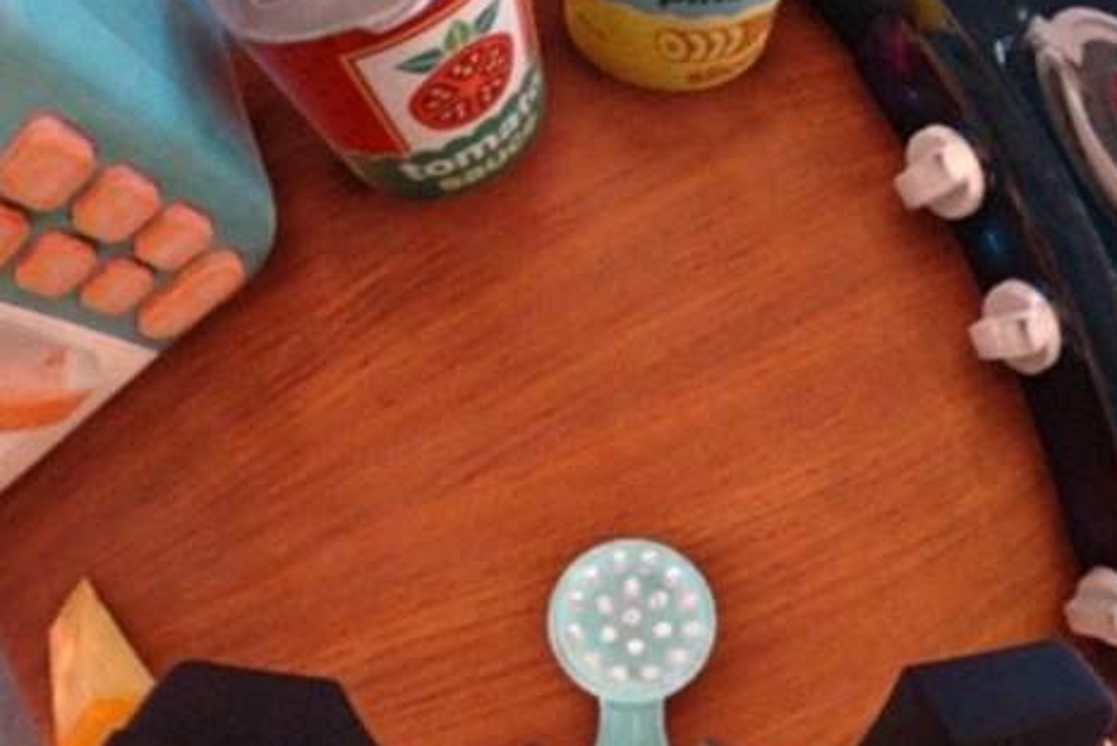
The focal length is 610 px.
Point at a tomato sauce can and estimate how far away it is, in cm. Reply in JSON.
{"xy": [475, 116], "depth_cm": 12.9}
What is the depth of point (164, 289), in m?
0.131
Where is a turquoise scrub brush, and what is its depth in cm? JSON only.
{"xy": [634, 634], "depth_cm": 14.3}
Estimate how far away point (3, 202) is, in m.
0.070
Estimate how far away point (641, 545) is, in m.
0.154
